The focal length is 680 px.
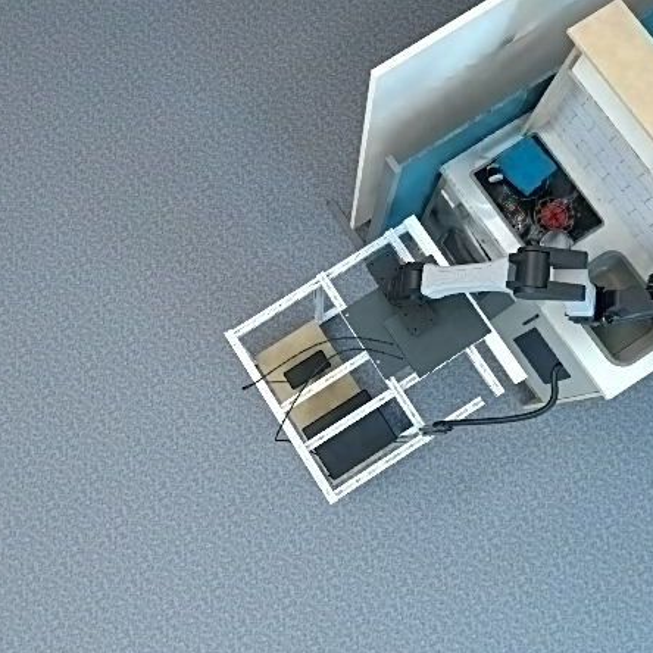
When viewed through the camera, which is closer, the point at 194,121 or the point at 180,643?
the point at 180,643

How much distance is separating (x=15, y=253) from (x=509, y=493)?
1786 millimetres

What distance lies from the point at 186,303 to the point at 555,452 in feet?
4.14

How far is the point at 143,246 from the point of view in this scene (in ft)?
7.43

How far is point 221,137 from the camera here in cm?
233.4

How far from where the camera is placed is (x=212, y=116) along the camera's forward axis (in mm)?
2347

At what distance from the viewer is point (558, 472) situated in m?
2.15

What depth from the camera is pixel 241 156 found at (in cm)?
232.3

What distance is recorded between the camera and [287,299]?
64.26 inches

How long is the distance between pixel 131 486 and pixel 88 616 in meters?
0.41

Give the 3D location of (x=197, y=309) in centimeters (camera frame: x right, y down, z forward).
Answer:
(-42.5, -5.6, 223.1)

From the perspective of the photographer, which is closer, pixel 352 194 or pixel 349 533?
pixel 349 533

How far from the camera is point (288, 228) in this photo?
89.80 inches

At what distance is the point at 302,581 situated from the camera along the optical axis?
2.09 meters

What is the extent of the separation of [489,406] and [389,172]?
0.96 metres

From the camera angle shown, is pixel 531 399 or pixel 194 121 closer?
pixel 531 399

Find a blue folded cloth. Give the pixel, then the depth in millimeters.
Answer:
[518,166], 1632 millimeters

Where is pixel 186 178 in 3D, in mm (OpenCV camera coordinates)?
(-480, -503, 2308)
